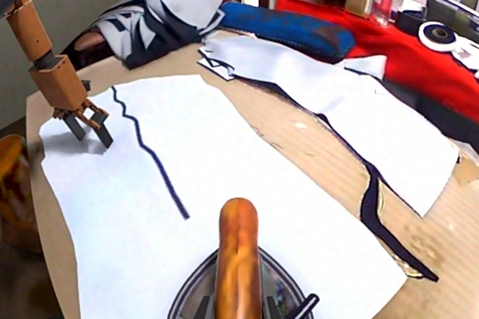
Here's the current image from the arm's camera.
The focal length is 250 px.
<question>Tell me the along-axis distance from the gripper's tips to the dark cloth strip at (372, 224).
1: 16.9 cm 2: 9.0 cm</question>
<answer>1</answer>
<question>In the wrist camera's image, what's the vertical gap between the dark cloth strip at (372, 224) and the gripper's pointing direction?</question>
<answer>up: 1.4 cm</answer>
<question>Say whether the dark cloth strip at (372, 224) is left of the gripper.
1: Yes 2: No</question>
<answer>2</answer>
